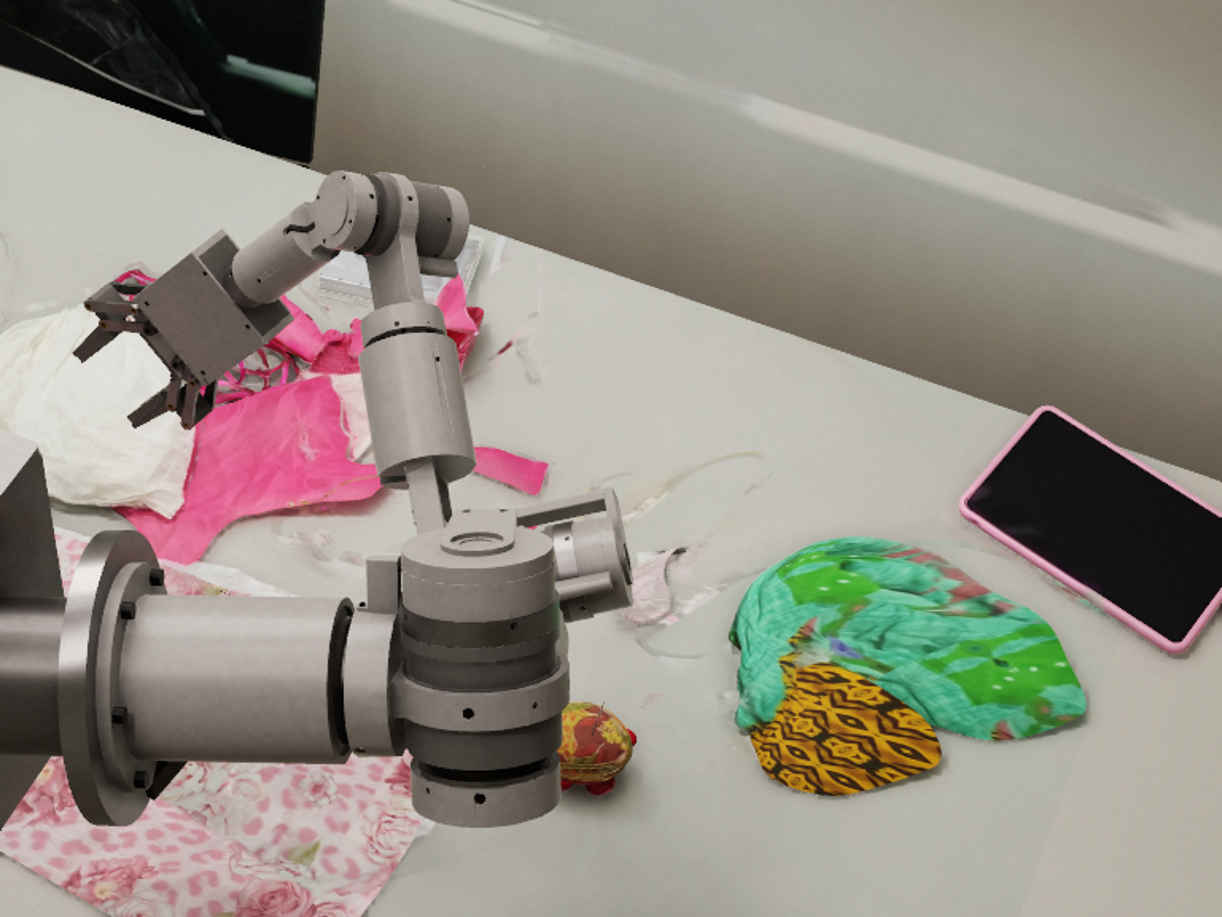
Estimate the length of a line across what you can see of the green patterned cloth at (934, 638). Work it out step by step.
Physical span: about 29.0 cm
Opposite edges: (730, 630), (1061, 643)
Apparent span = sqrt((1061 - 730)^2 + (643 - 630)^2) = 331 px
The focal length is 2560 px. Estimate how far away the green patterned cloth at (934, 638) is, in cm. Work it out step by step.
Depth = focal length * physical span / apparent span = 2560 * 29.0 / 331 = 224.3 cm
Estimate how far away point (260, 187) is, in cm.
259.4
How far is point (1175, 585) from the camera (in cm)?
231.5
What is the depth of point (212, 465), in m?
2.34
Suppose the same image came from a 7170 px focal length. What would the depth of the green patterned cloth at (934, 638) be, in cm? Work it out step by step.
Depth = focal length * physical span / apparent span = 7170 * 29.0 / 331 = 628.2 cm
